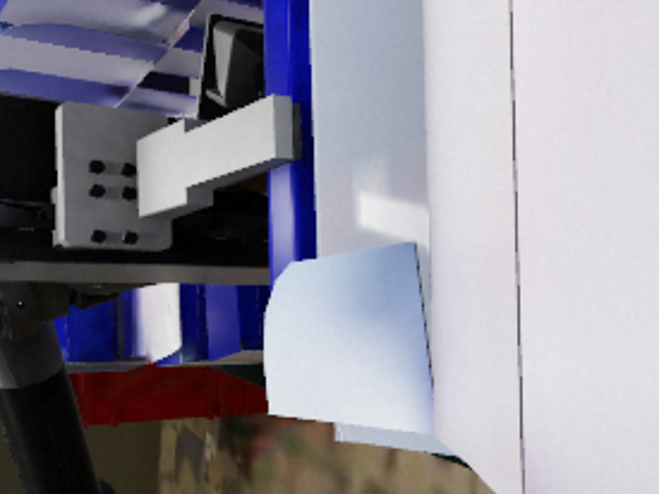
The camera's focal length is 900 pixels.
The camera is separated from the surface at (434, 303) by 0.15 m.
The distance from the camera to the surface at (307, 264) is 0.19 m.
Of the pair the surface at (65, 46) and the surface at (463, 442), the one farther out is the surface at (65, 46).
The distance from the camera to the surface at (506, 363) is 0.09 m.
When the surface at (149, 341) and the surface at (8, 176) are compared by camera distance, the farther is the surface at (149, 341).
A string stretched from the surface at (506, 363) to the surface at (434, 303) would measure 0.06 m.
The real-world distance between the surface at (8, 176) and the surface at (149, 341) is approximately 0.52 m.
